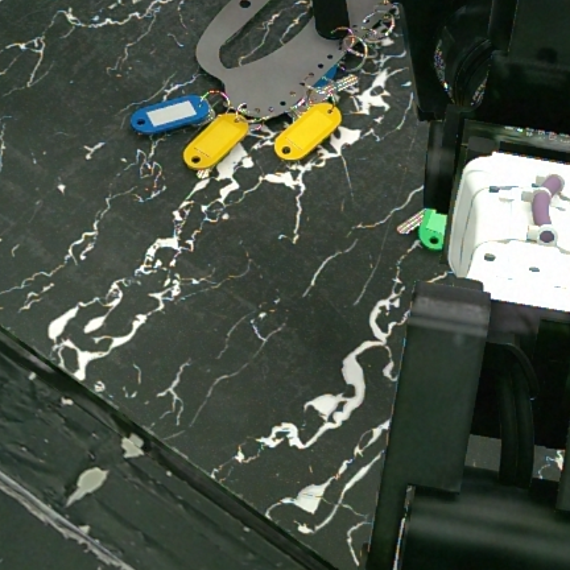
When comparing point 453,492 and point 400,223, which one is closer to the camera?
point 453,492

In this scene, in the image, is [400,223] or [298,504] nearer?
[298,504]

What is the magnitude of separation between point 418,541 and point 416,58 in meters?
0.415

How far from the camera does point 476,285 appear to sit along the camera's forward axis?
923mm

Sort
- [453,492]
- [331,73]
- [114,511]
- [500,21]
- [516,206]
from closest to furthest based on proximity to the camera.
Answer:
[453,492], [516,206], [500,21], [114,511], [331,73]

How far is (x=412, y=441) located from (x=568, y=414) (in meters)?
0.069

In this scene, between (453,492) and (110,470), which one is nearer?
(453,492)

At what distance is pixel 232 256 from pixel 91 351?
0.351 feet

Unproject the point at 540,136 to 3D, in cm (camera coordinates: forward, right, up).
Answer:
(111.3, 11.5, 6.7)

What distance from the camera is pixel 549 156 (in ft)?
3.562

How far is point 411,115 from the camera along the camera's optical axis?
1.517 m

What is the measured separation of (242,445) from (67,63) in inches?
11.53

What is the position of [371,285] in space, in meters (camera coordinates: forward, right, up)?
(1.439, 0.051, 0.000)

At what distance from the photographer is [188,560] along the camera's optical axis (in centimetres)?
132.8

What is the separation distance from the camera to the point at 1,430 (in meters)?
1.366

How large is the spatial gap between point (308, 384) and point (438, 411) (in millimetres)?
503

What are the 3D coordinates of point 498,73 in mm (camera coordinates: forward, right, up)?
(1131, 98, 97)

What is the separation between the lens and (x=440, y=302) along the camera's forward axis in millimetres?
902

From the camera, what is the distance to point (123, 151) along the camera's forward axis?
148.3 centimetres

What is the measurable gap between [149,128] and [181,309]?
13.0 centimetres

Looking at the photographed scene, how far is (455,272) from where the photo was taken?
107.4 cm

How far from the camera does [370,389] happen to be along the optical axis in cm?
139.7

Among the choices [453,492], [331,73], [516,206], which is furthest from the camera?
[331,73]
